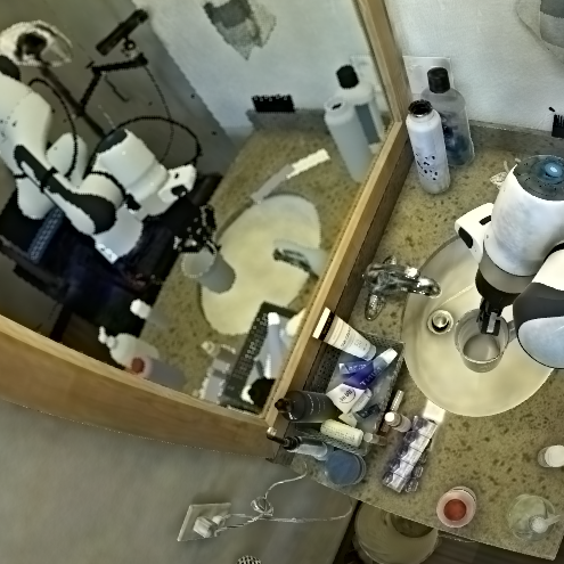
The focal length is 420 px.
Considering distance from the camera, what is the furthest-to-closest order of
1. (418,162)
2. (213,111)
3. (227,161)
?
(418,162) → (227,161) → (213,111)

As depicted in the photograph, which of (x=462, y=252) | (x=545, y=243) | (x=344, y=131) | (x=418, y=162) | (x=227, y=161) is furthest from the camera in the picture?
(x=462, y=252)

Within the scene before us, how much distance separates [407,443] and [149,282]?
538 millimetres

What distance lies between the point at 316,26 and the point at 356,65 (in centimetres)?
15.1

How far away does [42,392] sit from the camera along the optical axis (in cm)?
34.3

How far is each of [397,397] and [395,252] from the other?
327 mm

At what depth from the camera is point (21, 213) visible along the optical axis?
0.31m

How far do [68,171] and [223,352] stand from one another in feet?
1.09

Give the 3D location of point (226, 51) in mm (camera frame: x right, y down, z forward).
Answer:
(-78, -272, 446)

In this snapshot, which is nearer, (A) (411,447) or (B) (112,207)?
(B) (112,207)

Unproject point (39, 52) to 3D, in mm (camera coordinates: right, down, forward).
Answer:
(-217, -186, 278)

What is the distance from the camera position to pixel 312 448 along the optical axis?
70.0 cm

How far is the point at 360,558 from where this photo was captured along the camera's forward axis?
1.30m

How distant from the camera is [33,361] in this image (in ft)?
1.09

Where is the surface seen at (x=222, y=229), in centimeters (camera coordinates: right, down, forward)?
(-7.7, -6.6, 52.9)

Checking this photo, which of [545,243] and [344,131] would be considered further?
[344,131]

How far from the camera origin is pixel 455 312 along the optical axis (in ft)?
3.05

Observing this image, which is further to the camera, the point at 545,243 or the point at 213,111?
the point at 213,111

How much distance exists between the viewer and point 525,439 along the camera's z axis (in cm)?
61.6

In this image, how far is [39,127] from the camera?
303 millimetres

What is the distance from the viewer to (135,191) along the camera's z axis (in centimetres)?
40.7

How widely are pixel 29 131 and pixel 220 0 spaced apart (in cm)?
26.7

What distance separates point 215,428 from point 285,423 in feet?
0.66
